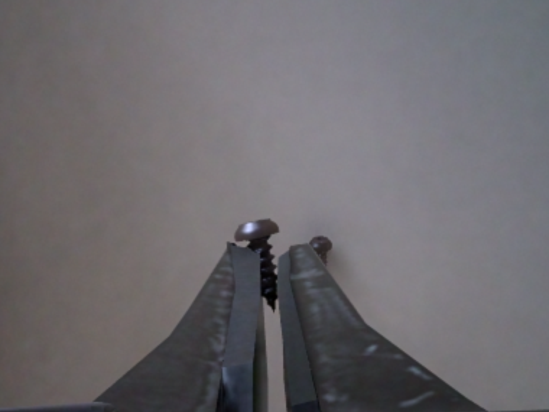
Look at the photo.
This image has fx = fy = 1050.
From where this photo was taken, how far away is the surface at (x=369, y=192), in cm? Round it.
28 centimeters, roughly.
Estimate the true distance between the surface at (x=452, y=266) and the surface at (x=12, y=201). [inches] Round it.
approx 5 inches
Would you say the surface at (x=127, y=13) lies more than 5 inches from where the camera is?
Yes.
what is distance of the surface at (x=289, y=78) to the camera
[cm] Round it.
About 27 centimeters.
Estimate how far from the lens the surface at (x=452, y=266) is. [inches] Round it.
It's roughly 11 inches from the lens.
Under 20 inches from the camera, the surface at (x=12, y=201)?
Yes.
